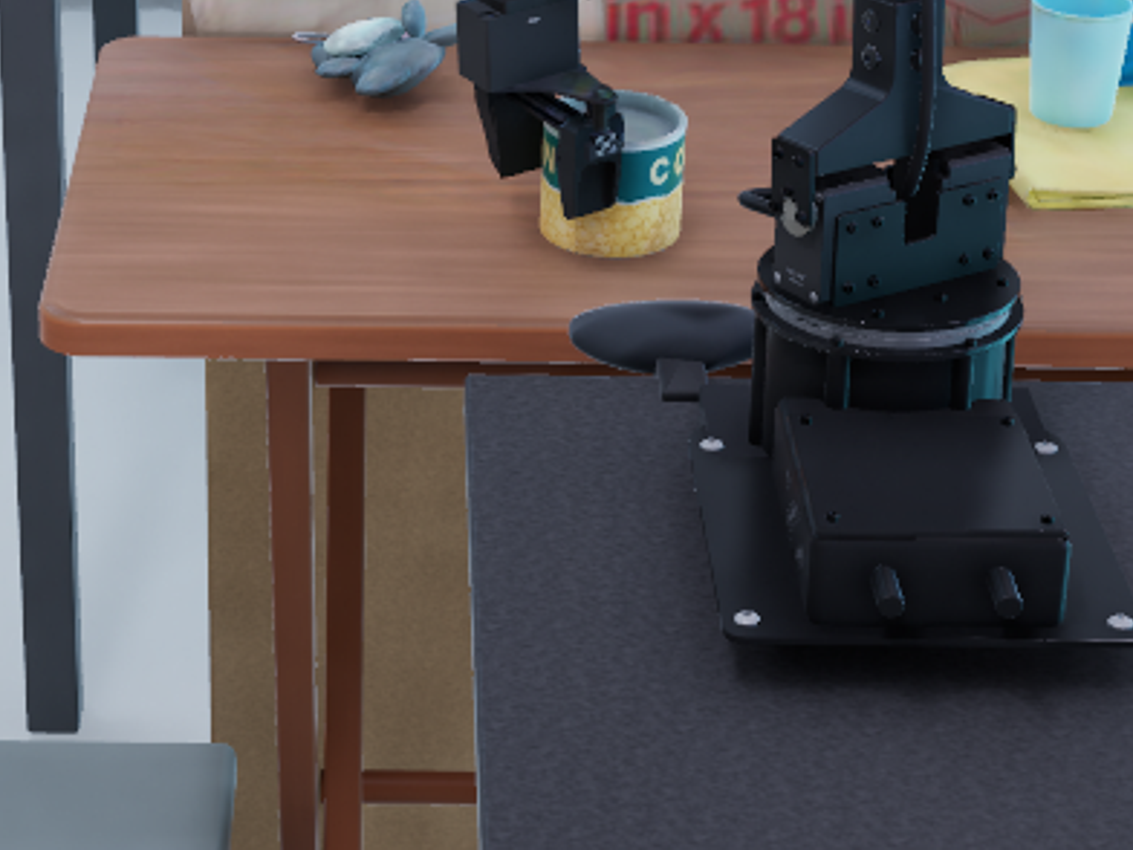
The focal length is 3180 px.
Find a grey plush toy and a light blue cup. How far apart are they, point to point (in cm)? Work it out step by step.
Grey plush toy: pixel (380, 67), depth: about 160.7 cm
Light blue cup: pixel (1070, 21), depth: about 154.6 cm
Difference in the image plane: about 33.6 cm
Depth difference = 160.7 - 154.6 = 6.1 cm
Straight-line distance = sqrt(difference in the image plane^2 + depth difference^2) = sqrt(33.6^2 + 6.1^2) = 34.1 cm
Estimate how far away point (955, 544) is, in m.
1.095
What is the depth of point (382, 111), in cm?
161.4
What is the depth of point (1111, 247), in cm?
146.8
